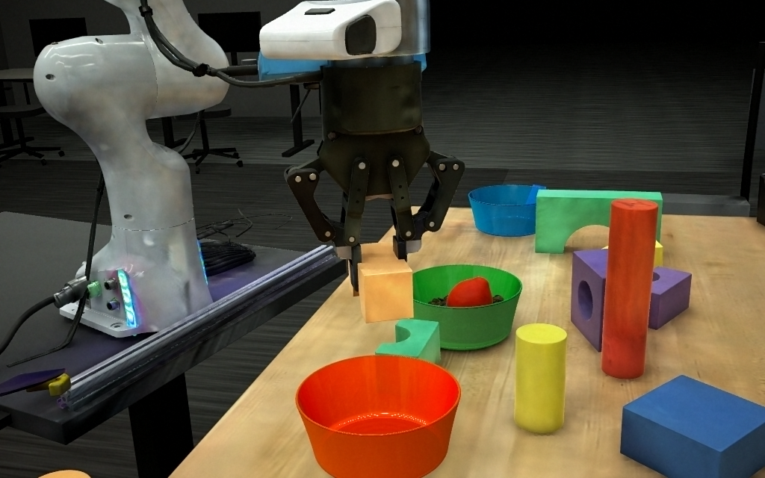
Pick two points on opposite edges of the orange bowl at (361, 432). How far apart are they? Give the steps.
True size ~ 10.5 cm
Edge pixels: (301, 416), (454, 416)
Apparent size = 454 - 301 = 153 px
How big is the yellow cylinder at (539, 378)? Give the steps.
True size ~ 8.3 cm
Edge pixels: (539, 433), (541, 323)
Apparent size = sqrt((541 - 539)**2 + (433 - 323)**2) = 110 px
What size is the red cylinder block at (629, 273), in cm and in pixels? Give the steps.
True size ~ 15.6 cm
Edge pixels: (622, 378), (635, 198)
Apparent size = sqrt((635 - 622)**2 + (378 - 198)**2) = 180 px
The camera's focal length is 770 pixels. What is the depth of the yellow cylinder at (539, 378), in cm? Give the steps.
Distance from the camera = focal length * true size / apparent size = 770 * 8.3 / 110 = 58.1 cm
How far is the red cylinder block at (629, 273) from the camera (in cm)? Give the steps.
Distance from the camera = focal length * true size / apparent size = 770 * 15.6 / 180 = 66.7 cm
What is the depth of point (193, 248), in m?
1.064
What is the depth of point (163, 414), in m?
1.165
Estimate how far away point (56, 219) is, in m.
1.664
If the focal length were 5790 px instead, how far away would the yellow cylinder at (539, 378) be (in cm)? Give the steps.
Distance from the camera = focal length * true size / apparent size = 5790 * 8.3 / 110 = 436.9 cm
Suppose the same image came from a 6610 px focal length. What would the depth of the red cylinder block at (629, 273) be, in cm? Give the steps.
Distance from the camera = focal length * true size / apparent size = 6610 * 15.6 / 180 = 572.9 cm
